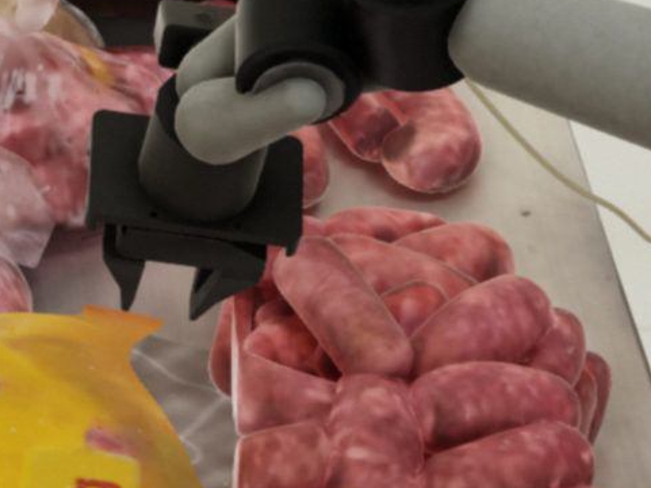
* **the pink sausage located at column 349, row 312 camera range:** 209 cm
* **estimated depth of the surface at column 513, row 476:** 203 cm
* **depth of the surface at column 88, row 10:** 243 cm
* **the surface at column 56, row 173–the pink sausage located at column 349, row 312 distance:** 24 cm
* **the surface at column 390, row 289 depth (from camera):** 212 cm
* **the surface at column 56, row 173 camera distance:** 226 cm
* **the surface at column 594, row 400 depth (from camera):** 214 cm
* **the surface at column 519, row 111 vs the surface at column 556, row 394 closest:** the surface at column 556, row 394
